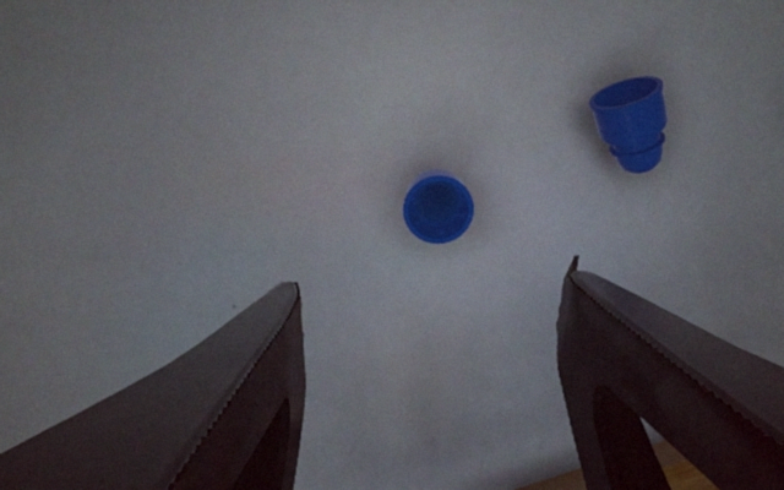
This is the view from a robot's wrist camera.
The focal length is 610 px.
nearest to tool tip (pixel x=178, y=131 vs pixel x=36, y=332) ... Pixel x=178, y=131
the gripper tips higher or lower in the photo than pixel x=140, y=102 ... Lower
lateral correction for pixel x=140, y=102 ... Left
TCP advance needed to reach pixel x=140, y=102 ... 0.073 m
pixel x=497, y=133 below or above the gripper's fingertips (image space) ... Above
